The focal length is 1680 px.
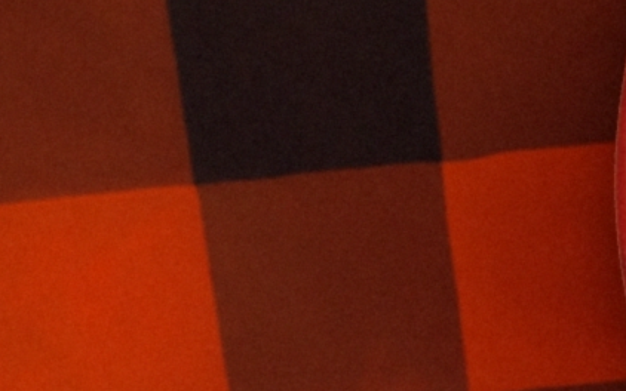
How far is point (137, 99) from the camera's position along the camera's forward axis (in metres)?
0.27

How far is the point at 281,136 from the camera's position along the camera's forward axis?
0.27 m

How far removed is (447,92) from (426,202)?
18mm

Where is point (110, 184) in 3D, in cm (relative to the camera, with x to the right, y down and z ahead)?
(-3.3, -0.2, 27.4)

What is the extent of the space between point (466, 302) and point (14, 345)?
0.07 meters

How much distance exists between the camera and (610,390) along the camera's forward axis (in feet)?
0.90

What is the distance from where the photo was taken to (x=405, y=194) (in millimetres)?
270

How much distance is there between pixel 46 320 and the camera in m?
0.28

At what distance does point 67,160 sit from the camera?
273 mm

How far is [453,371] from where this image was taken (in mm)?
276

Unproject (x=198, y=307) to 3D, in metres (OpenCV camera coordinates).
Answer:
(-0.019, 0.018, 0.277)

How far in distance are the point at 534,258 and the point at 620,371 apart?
24mm

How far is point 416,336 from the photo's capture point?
27.5cm

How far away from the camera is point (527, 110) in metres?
0.27

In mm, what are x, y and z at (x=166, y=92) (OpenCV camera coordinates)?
(-23, -16, 269)
